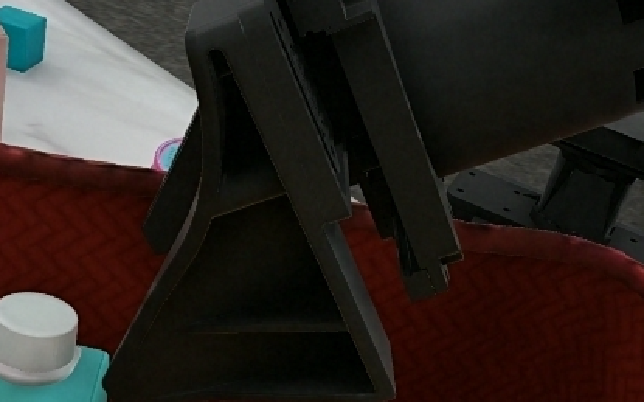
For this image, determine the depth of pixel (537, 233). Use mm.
around 387 mm
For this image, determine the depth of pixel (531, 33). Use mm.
around 217 mm
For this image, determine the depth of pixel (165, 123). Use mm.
around 780 mm
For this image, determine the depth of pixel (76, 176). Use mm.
around 338 mm
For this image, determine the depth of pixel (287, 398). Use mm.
around 234 mm
